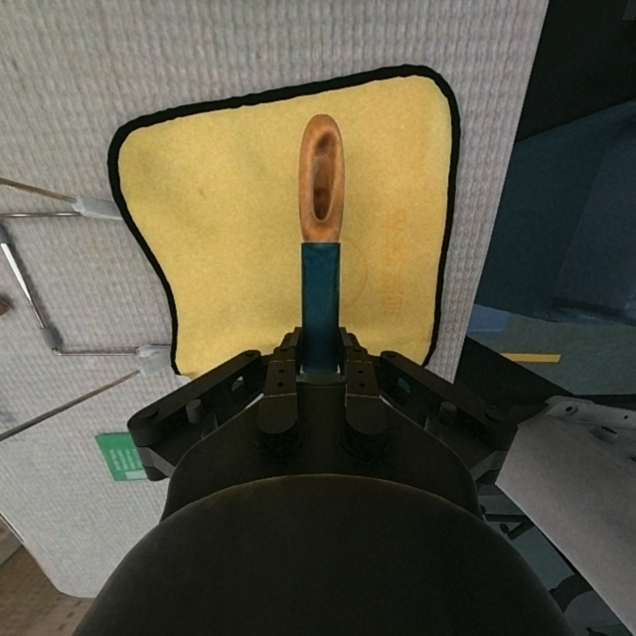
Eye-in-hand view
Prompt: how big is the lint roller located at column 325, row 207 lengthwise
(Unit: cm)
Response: 15.7

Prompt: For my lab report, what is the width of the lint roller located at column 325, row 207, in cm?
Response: 2.6

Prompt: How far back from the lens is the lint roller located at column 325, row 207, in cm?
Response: 12.9

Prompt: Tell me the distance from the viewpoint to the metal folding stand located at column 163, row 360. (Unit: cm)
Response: 19.7

